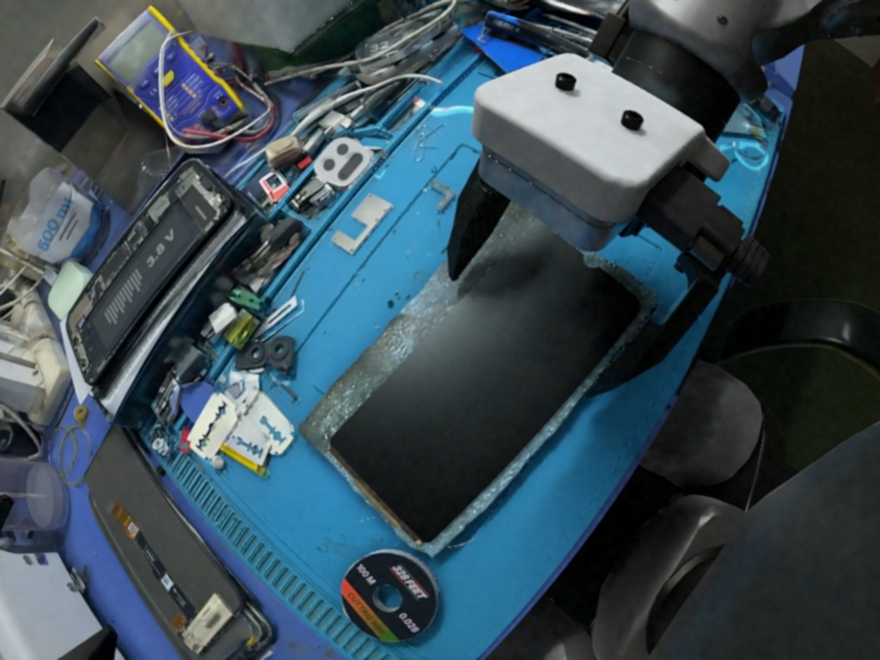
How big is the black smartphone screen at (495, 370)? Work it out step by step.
True span ≈ 16.3 cm
Edges: (372, 500), (594, 267)
Span in the image = √((594 − 372)² + (500 − 267)²) = 322 px
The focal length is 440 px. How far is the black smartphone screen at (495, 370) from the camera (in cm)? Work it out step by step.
Distance from the camera = focal length × true span / span in the image = 440 × 16.3 / 322 = 22.3 cm
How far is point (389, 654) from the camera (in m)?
0.19
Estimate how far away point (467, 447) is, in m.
0.20
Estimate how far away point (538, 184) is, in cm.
9.9
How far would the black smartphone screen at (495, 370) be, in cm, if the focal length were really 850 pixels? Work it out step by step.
Distance from the camera = focal length × true span / span in the image = 850 × 16.3 / 322 = 43.0 cm
